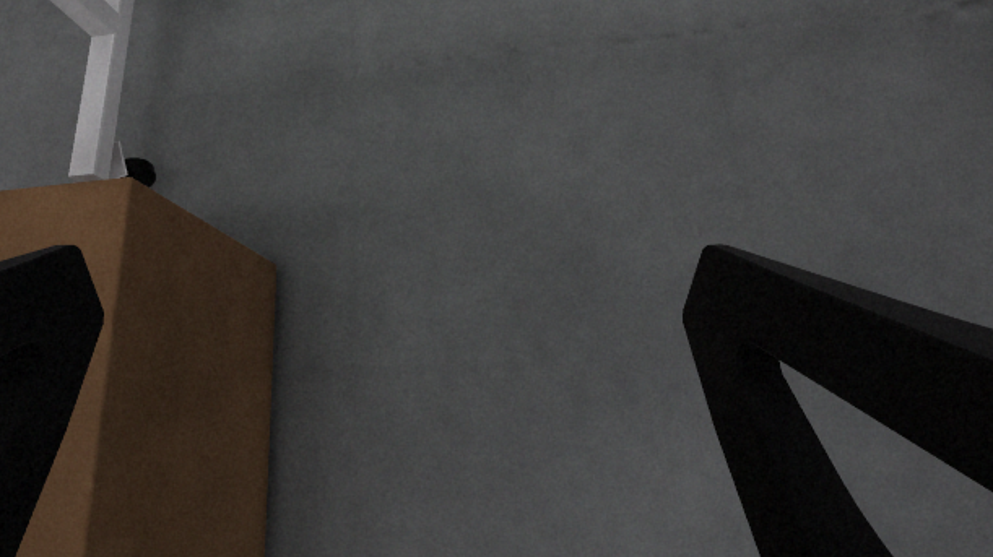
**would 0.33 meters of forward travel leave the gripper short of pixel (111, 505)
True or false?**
false

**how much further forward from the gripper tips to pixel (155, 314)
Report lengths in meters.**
0.243 meters

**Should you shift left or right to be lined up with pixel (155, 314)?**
left

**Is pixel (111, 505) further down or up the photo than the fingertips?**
down

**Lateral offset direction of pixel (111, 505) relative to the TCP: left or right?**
left

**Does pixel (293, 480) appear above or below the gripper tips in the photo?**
below

